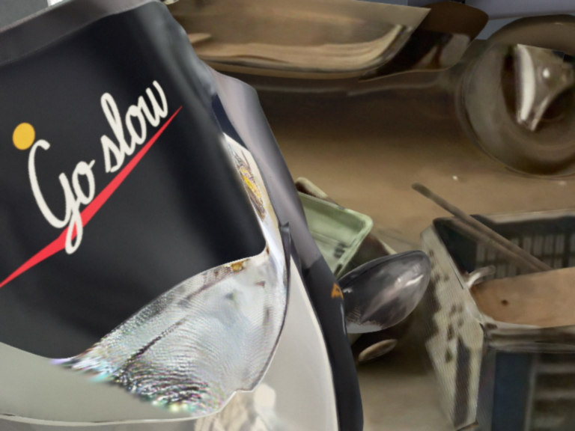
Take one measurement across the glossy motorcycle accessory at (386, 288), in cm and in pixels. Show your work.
Physical size ≈ 5.6 cm
Opposite edges: (379, 257), (395, 324)
Size in the image = √((395 - 379)² + (324 - 257)²) = 69 px
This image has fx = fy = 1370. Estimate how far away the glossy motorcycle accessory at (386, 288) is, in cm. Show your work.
Distance from the camera = focal length × physical size / size in the image = 1370 × 5.6 / 69 = 111.2 cm
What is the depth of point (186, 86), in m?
0.965
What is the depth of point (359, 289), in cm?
109.5
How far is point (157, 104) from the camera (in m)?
0.901
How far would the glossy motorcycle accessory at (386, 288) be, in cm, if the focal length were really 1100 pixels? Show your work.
Distance from the camera = focal length × physical size / size in the image = 1100 × 5.6 / 69 = 89.3 cm
